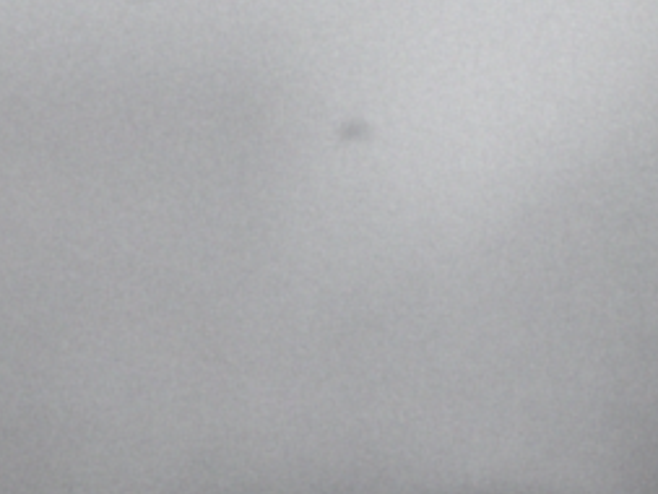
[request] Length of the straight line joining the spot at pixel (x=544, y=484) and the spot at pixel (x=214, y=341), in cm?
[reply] 2 cm
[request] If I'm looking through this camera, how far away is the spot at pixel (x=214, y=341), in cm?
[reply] 10 cm
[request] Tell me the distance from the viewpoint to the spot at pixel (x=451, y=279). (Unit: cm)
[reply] 10 cm
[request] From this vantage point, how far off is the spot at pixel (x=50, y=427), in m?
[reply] 0.11 m
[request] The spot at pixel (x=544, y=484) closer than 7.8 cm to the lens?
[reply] No
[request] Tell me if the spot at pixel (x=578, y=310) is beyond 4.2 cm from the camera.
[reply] Yes
